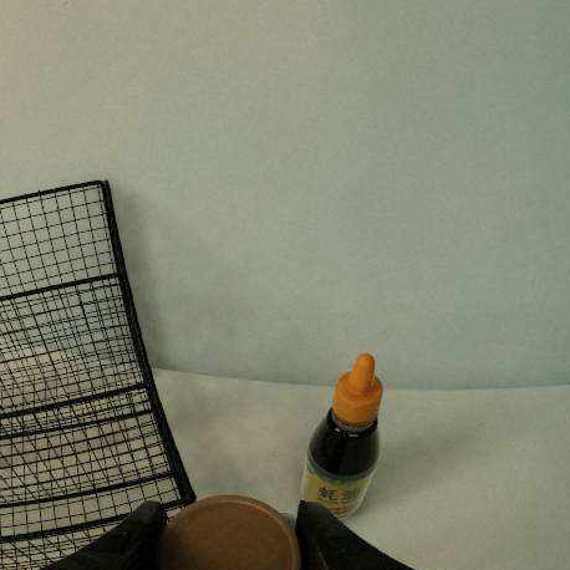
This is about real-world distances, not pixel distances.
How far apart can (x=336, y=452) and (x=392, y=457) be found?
142 millimetres

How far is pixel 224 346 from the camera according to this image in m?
0.435

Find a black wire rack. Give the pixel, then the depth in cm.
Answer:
(143, 359), 25.6 cm

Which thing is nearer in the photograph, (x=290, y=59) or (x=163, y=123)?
(x=290, y=59)

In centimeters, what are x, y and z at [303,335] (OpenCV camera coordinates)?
(1.8, 5.0, 41.6)

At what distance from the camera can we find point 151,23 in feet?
0.845

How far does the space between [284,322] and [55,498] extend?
10.46 inches

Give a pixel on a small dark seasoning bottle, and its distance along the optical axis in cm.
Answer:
[340,476], 27.3 cm

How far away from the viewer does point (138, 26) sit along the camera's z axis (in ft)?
0.850

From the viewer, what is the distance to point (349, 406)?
0.247 metres

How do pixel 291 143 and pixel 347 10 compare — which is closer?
pixel 347 10

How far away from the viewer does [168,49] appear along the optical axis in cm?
26.9

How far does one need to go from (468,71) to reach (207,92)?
7.92 inches

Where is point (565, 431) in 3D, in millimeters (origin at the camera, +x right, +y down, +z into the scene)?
(319, 171, 382)

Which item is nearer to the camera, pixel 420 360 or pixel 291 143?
pixel 291 143

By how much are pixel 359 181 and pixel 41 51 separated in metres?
0.292

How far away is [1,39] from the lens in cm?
26.1

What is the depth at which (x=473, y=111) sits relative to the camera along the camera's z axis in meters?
0.279

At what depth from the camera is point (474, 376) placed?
43.4cm
